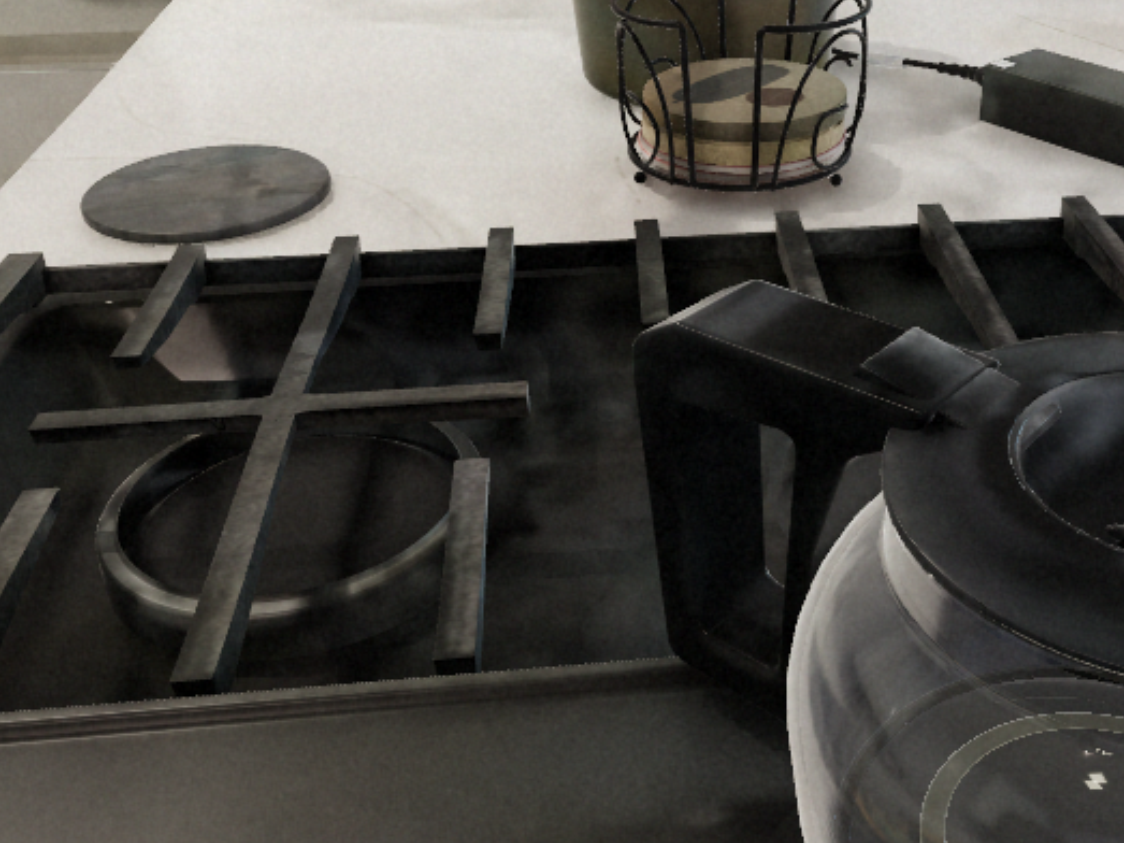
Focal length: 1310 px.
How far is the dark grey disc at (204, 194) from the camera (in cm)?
57.4
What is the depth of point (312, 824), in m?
0.275
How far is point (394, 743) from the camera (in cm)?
29.5
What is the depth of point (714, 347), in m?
0.247
